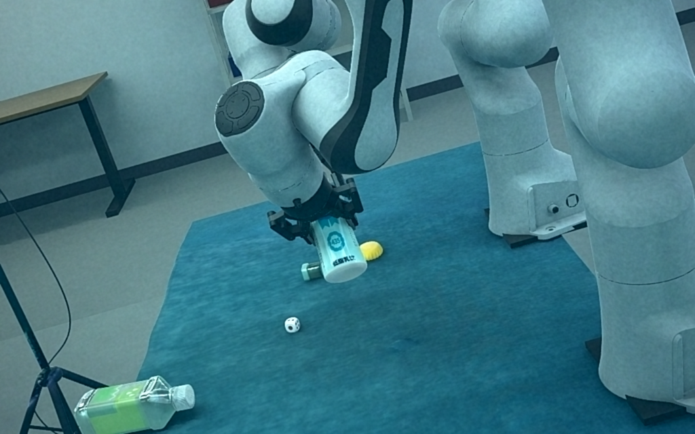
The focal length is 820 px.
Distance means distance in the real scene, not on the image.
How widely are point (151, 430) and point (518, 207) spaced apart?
2.175 ft

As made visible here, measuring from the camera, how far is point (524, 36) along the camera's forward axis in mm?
1179

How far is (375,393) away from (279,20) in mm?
524

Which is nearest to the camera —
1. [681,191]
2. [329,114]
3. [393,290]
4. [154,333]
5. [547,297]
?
[681,191]

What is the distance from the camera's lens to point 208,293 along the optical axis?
149.5 centimetres

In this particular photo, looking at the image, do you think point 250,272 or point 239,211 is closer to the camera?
point 250,272

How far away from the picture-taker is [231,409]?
3.660 ft

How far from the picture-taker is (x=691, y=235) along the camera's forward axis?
843 mm

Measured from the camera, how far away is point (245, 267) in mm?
1564

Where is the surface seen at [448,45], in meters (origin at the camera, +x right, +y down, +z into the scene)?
(0.165, -0.279, 1.341)

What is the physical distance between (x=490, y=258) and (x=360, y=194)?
0.498m

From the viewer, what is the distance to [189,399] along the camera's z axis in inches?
43.80

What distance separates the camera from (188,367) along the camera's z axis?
1.258m

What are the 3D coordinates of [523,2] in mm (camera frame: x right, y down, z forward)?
(253, -308, 1184)

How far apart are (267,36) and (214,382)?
1.648ft

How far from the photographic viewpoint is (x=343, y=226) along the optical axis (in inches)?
47.90

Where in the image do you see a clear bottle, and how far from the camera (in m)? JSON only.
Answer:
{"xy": [123, 411], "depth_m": 1.105}

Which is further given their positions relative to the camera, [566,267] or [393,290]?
[393,290]
